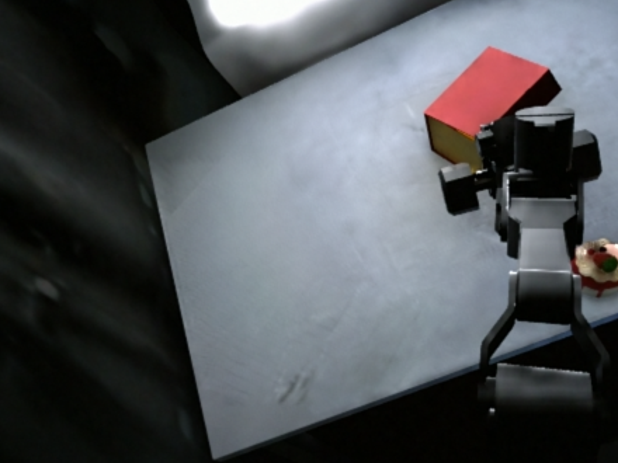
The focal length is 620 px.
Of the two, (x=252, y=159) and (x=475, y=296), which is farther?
(x=252, y=159)

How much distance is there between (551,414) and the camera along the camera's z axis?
418 mm

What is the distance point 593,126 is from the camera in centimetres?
91.2

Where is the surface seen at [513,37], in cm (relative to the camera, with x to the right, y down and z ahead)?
(32.7, -31.3, 101.9)

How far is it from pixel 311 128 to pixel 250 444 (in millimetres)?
521

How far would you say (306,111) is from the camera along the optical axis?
3.517 feet

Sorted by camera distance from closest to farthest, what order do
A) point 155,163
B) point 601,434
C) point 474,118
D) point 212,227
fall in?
point 601,434 < point 474,118 < point 212,227 < point 155,163

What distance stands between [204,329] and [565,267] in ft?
1.934

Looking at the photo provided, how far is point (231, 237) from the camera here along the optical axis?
100.2 centimetres

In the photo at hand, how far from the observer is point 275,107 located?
109.6 cm

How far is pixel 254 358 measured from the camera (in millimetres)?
898

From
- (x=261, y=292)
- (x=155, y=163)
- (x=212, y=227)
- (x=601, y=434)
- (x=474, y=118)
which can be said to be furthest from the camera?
(x=155, y=163)

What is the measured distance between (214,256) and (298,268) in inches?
5.86

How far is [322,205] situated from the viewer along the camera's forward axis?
0.980 metres

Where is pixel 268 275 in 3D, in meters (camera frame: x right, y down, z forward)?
(-0.062, 0.069, 0.952)

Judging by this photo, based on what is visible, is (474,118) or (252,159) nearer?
(474,118)

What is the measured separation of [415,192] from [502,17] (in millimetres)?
348

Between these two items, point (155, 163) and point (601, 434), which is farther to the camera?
point (155, 163)

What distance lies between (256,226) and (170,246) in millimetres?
155

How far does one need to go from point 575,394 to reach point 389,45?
2.602 ft

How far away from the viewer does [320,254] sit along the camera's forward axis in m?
0.943

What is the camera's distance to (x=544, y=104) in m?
0.852

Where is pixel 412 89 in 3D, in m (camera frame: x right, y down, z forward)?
(0.169, -0.235, 1.030)
